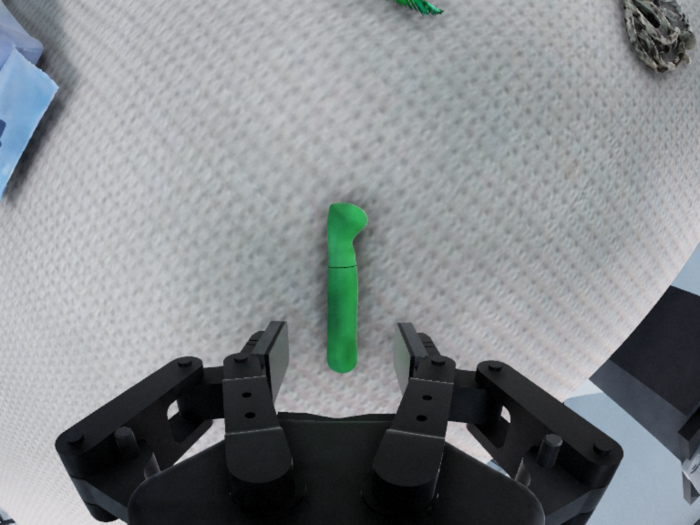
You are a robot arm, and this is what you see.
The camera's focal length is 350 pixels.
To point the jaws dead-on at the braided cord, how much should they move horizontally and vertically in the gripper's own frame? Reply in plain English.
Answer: To point right at the braided cord, I need to shift 7.6 inches right and 7.8 inches up.
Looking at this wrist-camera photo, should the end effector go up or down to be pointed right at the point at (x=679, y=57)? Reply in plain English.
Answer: Aiming the end effector at the point at (x=679, y=57) requires, in the camera image, a move up.
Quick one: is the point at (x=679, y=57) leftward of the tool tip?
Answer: No.
